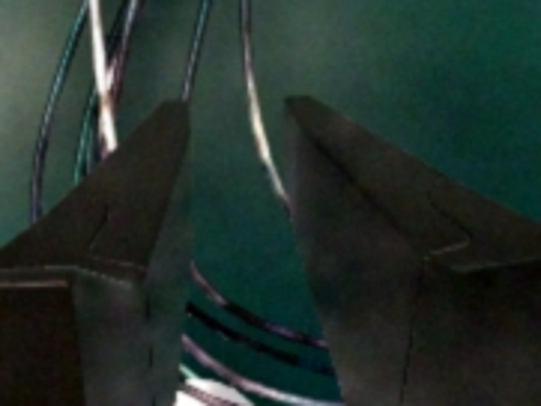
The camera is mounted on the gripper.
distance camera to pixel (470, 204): 0.074 metres
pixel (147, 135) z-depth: 0.091 metres
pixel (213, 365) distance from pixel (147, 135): 0.079 metres
